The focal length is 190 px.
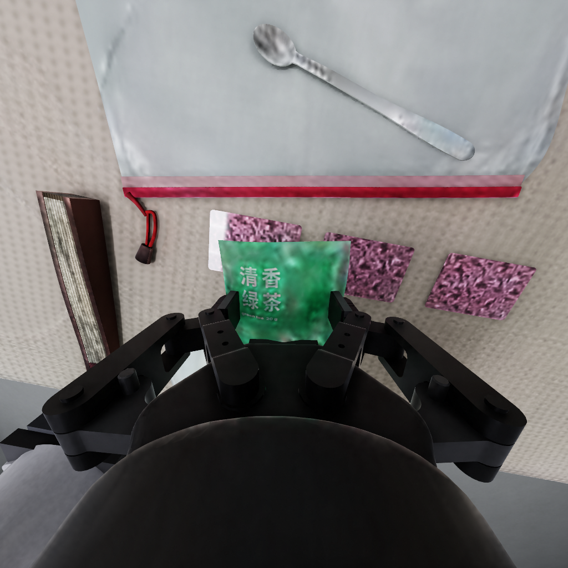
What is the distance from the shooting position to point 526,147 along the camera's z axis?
0.153 m

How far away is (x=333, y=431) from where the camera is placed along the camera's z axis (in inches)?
1.02

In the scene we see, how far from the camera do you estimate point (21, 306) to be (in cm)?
22.7

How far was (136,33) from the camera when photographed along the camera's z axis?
0.139 metres

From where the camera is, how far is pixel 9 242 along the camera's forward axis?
201 mm

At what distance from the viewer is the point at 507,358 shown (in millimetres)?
224

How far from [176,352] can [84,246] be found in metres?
0.159

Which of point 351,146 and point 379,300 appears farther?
point 379,300

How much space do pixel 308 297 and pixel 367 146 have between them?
13.1 cm

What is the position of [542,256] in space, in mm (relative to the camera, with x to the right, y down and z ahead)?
(244, -26, 184)

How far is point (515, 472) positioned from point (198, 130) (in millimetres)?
598

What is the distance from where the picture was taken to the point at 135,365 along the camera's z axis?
0.073 meters

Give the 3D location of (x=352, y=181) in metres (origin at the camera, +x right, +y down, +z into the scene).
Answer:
(0.058, -0.088, 0.166)

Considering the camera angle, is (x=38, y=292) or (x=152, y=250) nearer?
(x=152, y=250)

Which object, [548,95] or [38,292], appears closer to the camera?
[548,95]

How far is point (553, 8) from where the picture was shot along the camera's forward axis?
12.7 centimetres

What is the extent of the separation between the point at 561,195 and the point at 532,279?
2.98 inches
